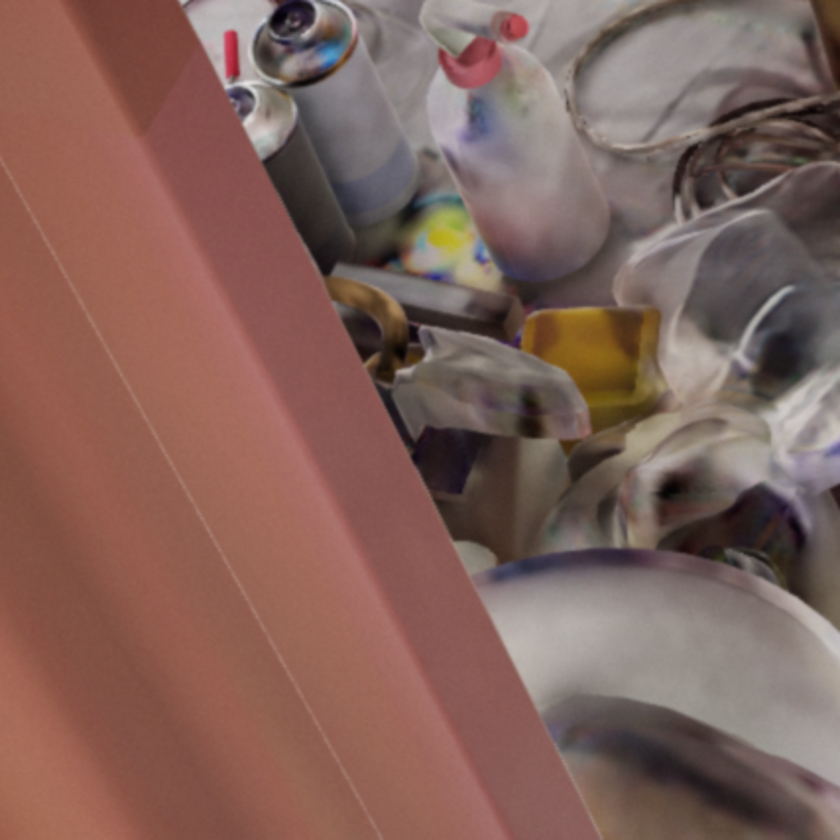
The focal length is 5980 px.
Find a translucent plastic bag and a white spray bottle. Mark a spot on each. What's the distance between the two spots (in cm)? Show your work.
Translucent plastic bag: at (803, 319), depth ≈ 303.6 cm
White spray bottle: at (473, 99), depth ≈ 317.7 cm
Offset across the image ≈ 20.9 cm
Depth offset = 317.7 - 303.6 = 14.1 cm
Distance = √(offset across the image² + depth offset²) = √(20.9² + 14.1²) = 25.2 cm
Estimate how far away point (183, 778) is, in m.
2.209
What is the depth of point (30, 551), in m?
2.096
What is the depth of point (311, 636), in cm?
201.5
